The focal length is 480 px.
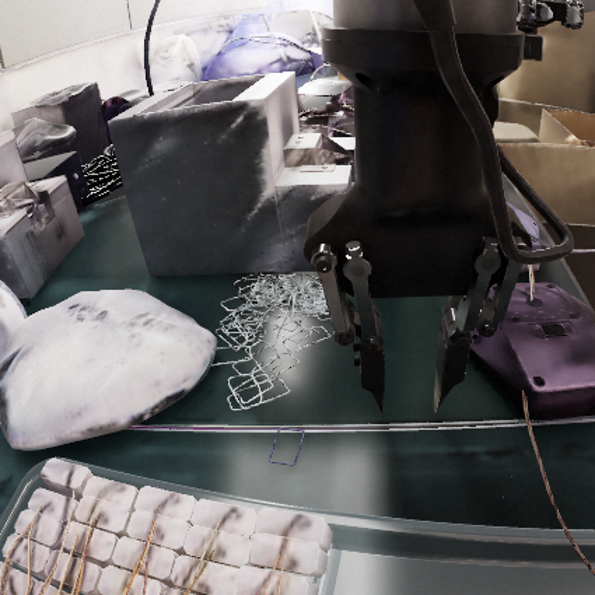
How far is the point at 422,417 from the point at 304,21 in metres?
1.66

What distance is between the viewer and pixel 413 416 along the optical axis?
260 mm

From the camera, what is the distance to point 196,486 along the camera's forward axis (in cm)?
23.9

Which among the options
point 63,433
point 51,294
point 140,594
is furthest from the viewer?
point 51,294

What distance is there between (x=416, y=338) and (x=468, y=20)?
9.00 inches

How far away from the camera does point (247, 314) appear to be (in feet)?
1.15

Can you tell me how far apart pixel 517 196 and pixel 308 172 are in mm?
265

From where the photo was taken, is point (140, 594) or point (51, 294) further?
point (51, 294)

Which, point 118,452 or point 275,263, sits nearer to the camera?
point 118,452

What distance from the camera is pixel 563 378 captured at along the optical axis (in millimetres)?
233

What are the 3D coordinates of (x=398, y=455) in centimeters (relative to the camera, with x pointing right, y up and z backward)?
(5.3, -8.4, -23.9)

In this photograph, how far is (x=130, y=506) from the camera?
198 millimetres

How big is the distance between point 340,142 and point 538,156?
0.80 m

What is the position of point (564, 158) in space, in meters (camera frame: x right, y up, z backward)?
(0.629, 0.356, -1.001)

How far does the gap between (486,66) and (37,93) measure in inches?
35.81

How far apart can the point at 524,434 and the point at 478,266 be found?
0.390 ft

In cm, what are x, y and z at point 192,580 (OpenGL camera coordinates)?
(-4.5, -10.9, -16.4)

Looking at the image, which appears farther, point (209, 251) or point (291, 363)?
point (209, 251)

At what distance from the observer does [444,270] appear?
0.620 ft

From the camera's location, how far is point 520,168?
1033mm

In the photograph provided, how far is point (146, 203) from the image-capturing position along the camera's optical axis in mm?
380

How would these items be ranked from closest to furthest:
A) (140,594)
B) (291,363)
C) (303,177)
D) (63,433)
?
(140,594) → (63,433) → (291,363) → (303,177)

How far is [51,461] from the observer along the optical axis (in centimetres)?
22.3
